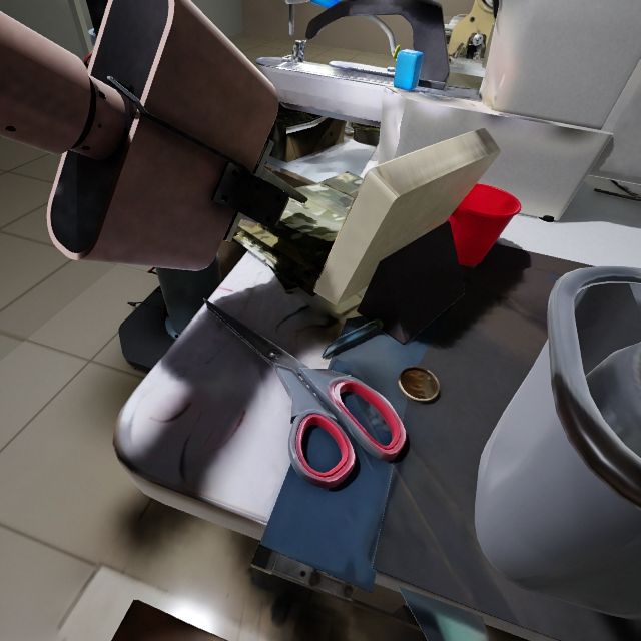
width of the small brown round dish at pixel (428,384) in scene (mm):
34
